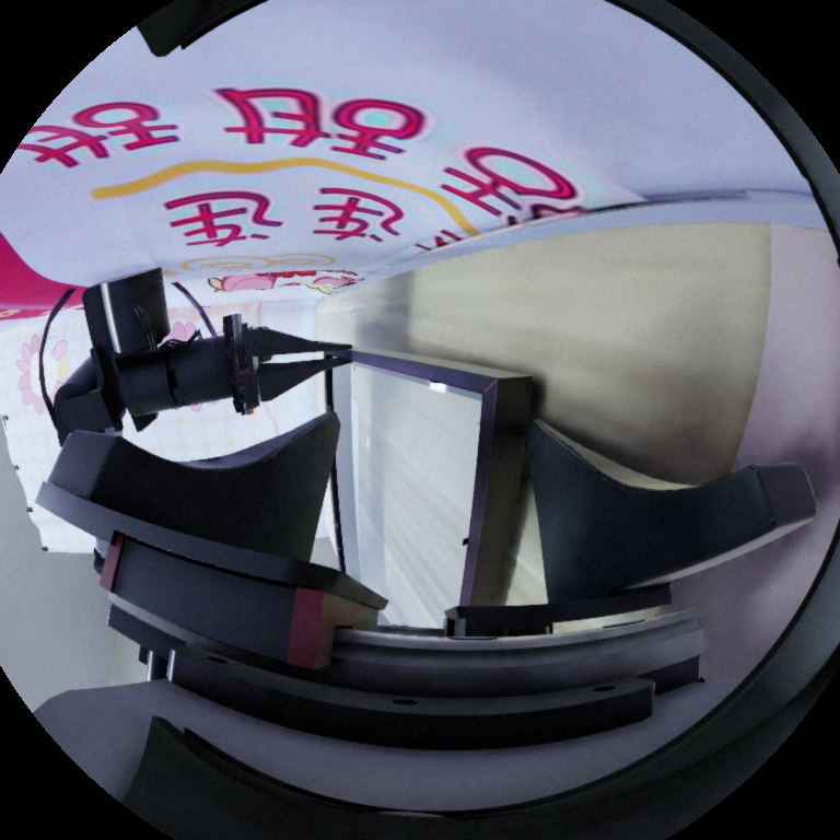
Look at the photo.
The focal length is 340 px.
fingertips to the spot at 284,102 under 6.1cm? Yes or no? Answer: no
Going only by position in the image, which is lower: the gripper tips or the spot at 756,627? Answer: the spot at 756,627
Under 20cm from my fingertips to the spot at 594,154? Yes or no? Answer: yes
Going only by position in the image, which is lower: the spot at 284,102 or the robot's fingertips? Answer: the robot's fingertips
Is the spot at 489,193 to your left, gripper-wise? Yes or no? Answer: no
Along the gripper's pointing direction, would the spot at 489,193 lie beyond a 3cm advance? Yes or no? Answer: yes
